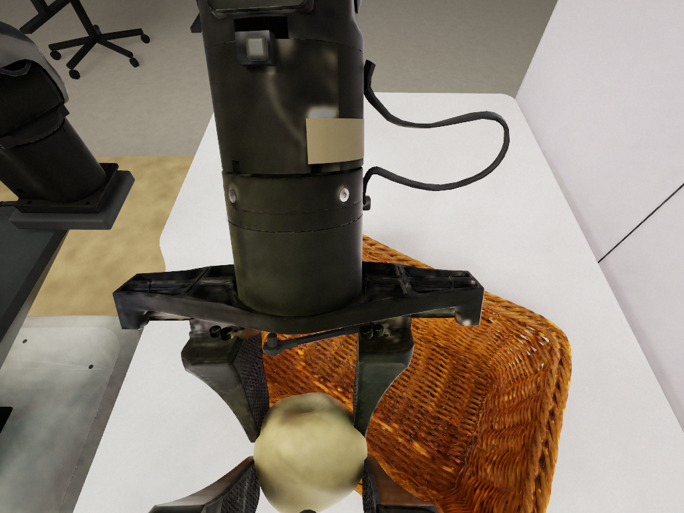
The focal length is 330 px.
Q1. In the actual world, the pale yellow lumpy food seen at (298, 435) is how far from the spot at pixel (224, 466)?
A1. Approximately 20.8 cm.

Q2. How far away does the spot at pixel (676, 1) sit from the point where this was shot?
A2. Approximately 35.1 cm.

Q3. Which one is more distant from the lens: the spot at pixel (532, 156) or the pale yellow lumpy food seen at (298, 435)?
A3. The spot at pixel (532, 156).

